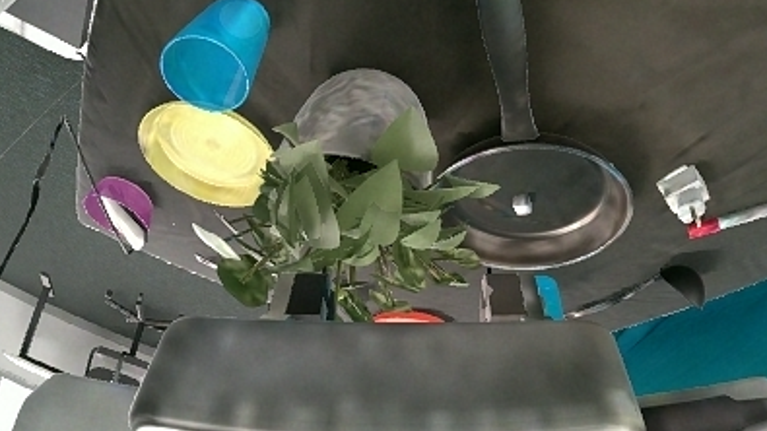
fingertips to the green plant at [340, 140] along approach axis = 178mm
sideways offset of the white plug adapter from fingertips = right: 289mm
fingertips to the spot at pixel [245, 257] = 221mm
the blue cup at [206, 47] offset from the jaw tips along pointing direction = 269mm
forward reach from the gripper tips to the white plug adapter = 264mm
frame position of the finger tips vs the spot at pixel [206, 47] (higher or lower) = lower
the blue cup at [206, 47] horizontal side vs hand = left
